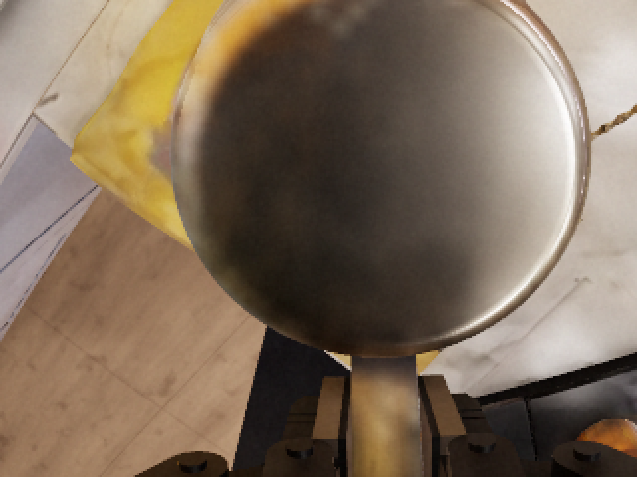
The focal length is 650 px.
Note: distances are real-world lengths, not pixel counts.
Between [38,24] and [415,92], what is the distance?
0.378m

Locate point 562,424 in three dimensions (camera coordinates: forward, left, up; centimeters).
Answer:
(47.8, -19.3, -14.7)

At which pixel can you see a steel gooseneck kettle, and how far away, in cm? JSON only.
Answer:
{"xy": [363, 128], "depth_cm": 12.2}

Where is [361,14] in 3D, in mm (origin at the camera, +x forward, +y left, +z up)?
(114, -7, 41)

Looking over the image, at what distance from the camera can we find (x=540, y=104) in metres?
0.118

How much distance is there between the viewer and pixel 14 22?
408mm

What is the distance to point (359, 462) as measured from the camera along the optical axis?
0.132m

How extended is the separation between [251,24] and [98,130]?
1.143 ft

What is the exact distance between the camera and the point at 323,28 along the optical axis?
0.380 feet

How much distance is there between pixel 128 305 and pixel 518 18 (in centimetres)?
142.1

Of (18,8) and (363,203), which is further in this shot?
(18,8)

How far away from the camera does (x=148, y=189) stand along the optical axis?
0.447 m

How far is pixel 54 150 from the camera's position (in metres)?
0.649

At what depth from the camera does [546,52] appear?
0.115 m

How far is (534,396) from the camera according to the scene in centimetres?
47.1

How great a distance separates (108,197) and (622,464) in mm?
1351
